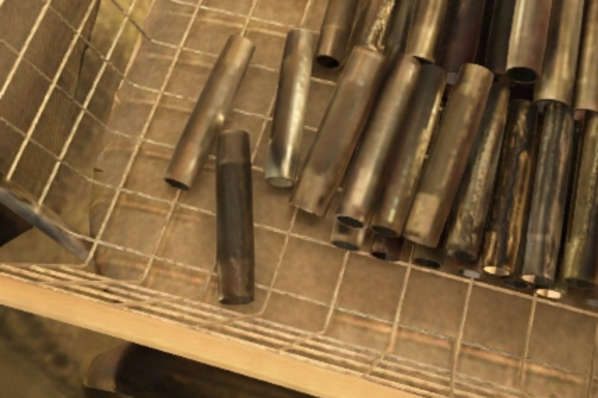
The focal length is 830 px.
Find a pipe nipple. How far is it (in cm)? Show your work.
Pixel: (555, 147)
Edge pixels: (535, 284), (558, 103)
Span in pixels = sqrt((558 - 535)**2 + (284 - 103)**2) = 182 px
Actual span ~ 10.4 cm
Depth = focal length * actual span / span in pixels = 830 * 10.4 / 182 = 47.4 cm
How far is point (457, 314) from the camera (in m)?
0.477
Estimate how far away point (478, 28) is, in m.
0.515
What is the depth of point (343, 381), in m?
0.308
